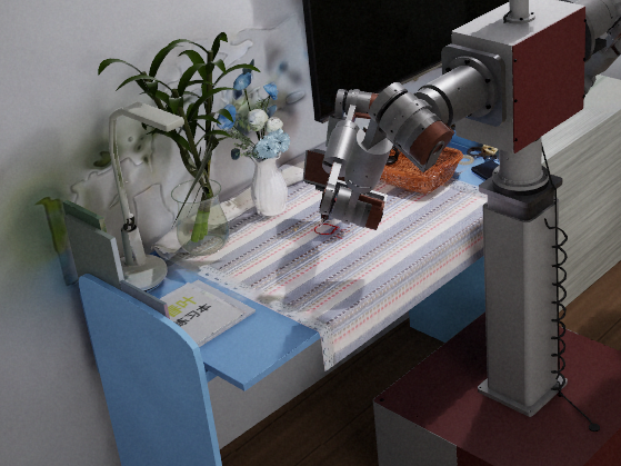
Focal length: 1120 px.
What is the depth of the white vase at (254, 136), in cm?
306.6
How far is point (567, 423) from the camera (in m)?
2.870
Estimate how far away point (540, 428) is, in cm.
285.9
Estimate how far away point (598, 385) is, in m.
2.991
